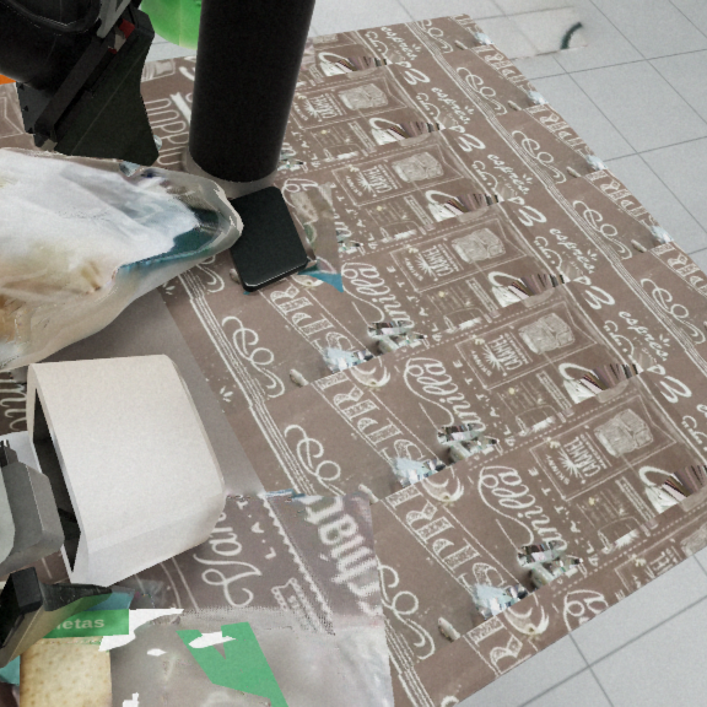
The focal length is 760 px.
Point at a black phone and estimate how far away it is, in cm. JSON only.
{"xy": [269, 247], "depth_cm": 72.1}
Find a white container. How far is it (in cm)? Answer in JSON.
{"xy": [133, 471], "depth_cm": 47.7}
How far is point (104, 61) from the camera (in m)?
0.442
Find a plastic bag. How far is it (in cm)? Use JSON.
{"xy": [107, 239], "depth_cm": 62.3}
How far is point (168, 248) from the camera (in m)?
0.636
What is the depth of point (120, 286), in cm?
59.0
